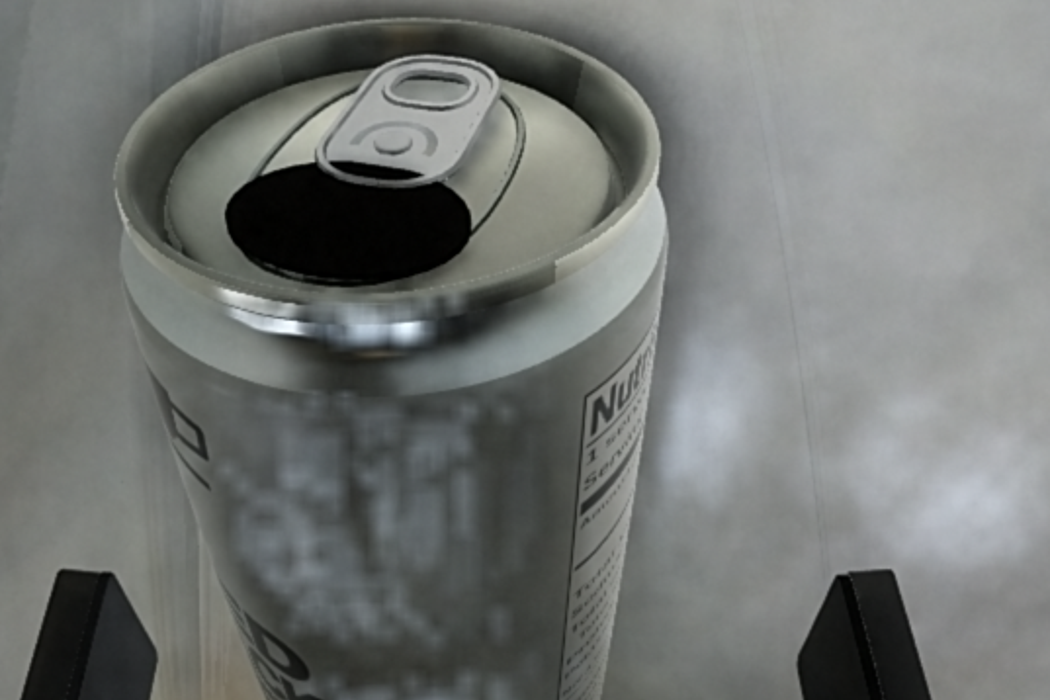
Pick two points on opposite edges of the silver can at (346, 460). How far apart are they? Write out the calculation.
True size ≈ 4.9 cm
Edge pixels: (180, 470), (641, 445)
Size in the image = √((641 - 180)² + (470 - 445)²) = 462 px
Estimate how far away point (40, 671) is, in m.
0.089
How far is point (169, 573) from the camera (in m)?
0.216
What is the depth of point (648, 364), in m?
0.102
